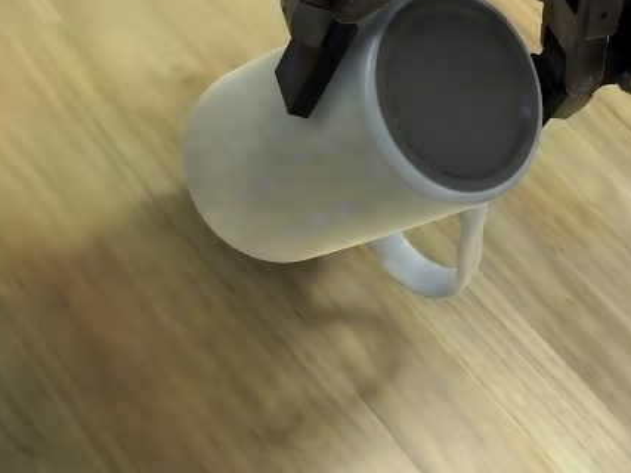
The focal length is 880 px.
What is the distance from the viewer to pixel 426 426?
1.150 ft

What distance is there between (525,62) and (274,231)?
0.361ft

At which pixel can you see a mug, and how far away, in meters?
(336, 176), 0.272 meters

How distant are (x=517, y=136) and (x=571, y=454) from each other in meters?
0.16

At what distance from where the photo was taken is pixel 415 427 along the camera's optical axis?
34.9 centimetres

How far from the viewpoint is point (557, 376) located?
0.39 m

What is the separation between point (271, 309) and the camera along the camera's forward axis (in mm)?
368

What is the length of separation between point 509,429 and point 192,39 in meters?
0.26

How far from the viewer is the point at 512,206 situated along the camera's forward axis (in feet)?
1.52

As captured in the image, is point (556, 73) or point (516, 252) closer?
point (556, 73)

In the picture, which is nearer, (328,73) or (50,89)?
(328,73)

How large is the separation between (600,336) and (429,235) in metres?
0.10

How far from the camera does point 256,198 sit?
12.39 inches

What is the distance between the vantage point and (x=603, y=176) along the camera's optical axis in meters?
0.51

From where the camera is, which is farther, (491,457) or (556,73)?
(491,457)

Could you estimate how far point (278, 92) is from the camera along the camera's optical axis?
0.29 metres

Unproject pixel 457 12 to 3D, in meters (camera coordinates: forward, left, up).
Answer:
(0.266, -0.043, 0.069)

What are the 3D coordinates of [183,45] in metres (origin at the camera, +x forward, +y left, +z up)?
(0.473, 0.069, 0.101)
